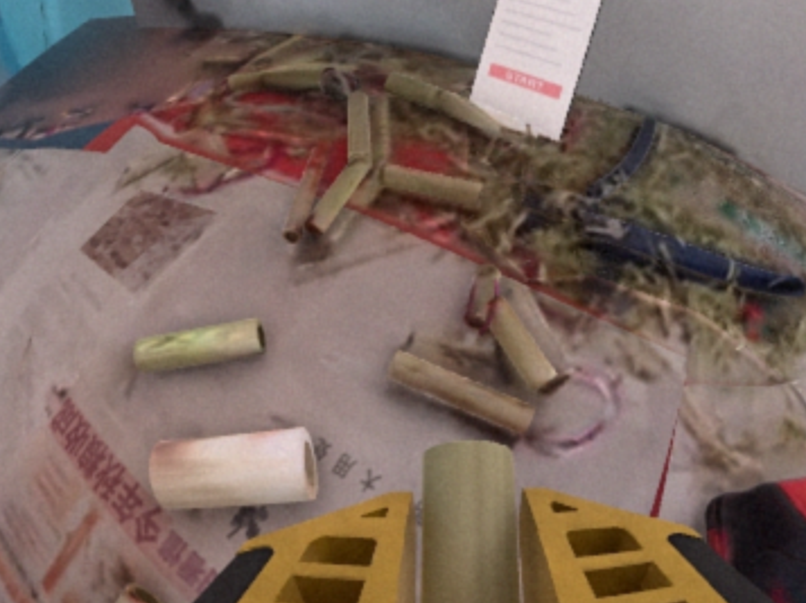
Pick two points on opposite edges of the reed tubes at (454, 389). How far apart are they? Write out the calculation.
Physical size ~ 6.5 cm
Edge pixels: (390, 363), (530, 421)
Size in pixels = sqrt((530 - 390)**2 + (421 - 363)**2) = 152 px
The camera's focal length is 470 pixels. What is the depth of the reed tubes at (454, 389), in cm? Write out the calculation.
Depth = focal length * physical size / size in pixels = 470 * 6.5 / 152 = 20.1 cm
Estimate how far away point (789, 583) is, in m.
0.128
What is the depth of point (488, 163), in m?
0.296
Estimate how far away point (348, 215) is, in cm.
26.5
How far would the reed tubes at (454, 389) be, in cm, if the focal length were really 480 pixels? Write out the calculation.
Depth = focal length * physical size / size in pixels = 480 * 6.5 / 152 = 20.5 cm
